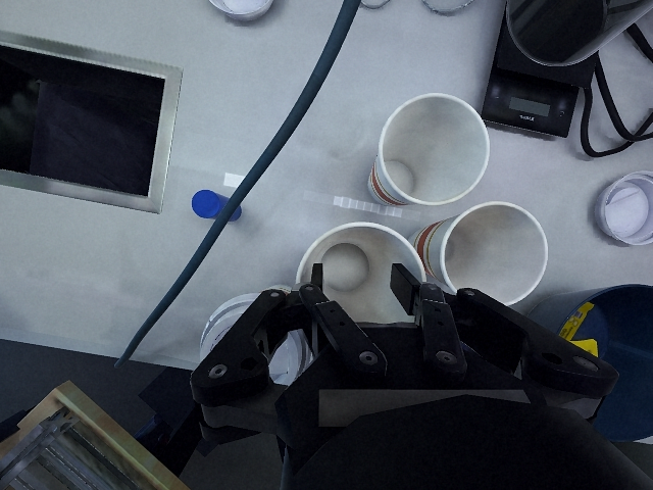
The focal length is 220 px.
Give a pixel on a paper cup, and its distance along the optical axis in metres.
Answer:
(422, 145), 0.233 metres

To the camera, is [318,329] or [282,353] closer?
[318,329]

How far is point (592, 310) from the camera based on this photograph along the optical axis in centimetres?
29.8

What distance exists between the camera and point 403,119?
19.2cm

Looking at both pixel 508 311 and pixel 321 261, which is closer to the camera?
pixel 508 311

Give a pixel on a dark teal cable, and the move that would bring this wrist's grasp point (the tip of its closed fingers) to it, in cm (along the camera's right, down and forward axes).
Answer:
(162, 306), offset (-17.3, 3.4, 2.7)

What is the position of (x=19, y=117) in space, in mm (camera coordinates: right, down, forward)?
(-464, -192, 328)

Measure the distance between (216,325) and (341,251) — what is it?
0.145 meters

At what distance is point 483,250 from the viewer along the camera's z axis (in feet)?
0.781

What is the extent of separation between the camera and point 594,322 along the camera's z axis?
11.76 inches

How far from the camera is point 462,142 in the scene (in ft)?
0.636

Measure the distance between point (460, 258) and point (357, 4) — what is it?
0.844ft

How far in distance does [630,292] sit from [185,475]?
1.967 m

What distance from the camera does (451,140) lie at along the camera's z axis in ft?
0.666

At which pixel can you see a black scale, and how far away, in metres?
(515,95), 0.270 metres

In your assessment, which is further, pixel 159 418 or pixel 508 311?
pixel 159 418

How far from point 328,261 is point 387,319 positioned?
102 mm

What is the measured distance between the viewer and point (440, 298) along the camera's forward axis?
11.1cm

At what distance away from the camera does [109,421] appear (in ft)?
1.388

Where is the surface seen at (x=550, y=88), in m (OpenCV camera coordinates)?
(0.278, -0.195, 0.270)
